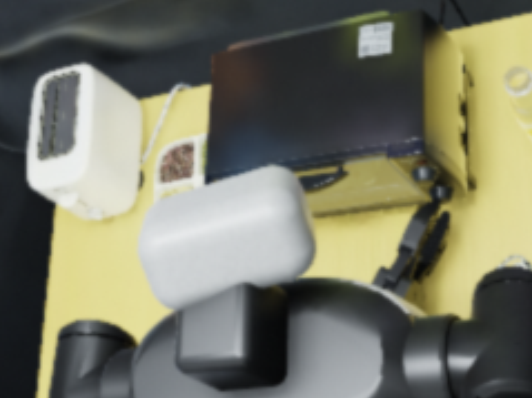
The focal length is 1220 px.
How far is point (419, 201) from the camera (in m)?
1.83
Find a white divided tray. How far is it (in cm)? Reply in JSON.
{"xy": [196, 174], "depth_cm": 206.8}
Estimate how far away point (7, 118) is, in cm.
234.3
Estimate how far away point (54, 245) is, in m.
2.19
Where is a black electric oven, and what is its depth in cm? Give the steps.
Position in the image: (370, 141)
Edges: (207, 131), (469, 101)
Size in the image = √((469 - 207)² + (131 - 101)²) = 264 px
Actual size ≈ 39.5 cm
Distance from the camera = focal length · actual size / size in the image = 1220 · 39.5 / 264 = 182.5 cm
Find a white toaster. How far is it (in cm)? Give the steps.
Position in the image: (94, 123)
Edges: (80, 217), (88, 64)
Size in the image = √((88 - 80)² + (217 - 64)²) = 153 px
Actual size ≈ 26.6 cm
Distance from the camera = focal length · actual size / size in the image = 1220 · 26.6 / 153 = 212.1 cm
